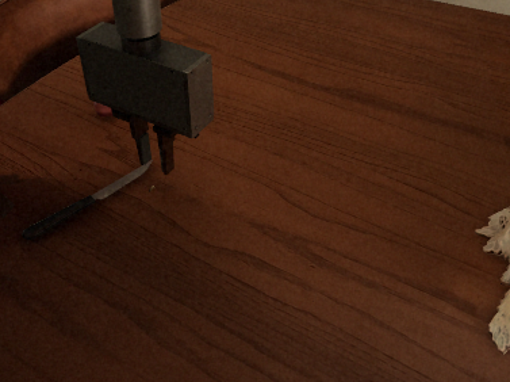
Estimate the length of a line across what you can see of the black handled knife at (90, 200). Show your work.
Real size ≈ 17.5 cm
Edges: (23, 237), (146, 170)
Size in the image = √((146 − 23)² + (237 − 170)²) = 140 px
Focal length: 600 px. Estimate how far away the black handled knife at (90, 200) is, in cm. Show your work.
Depth = focal length × real size / size in the image = 600 × 17.5 / 140 = 75.0 cm
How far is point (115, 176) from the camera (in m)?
0.786
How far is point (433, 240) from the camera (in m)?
0.684
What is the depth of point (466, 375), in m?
0.553
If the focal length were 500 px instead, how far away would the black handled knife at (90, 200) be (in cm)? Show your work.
Depth = focal length × real size / size in the image = 500 × 17.5 / 140 = 62.5 cm
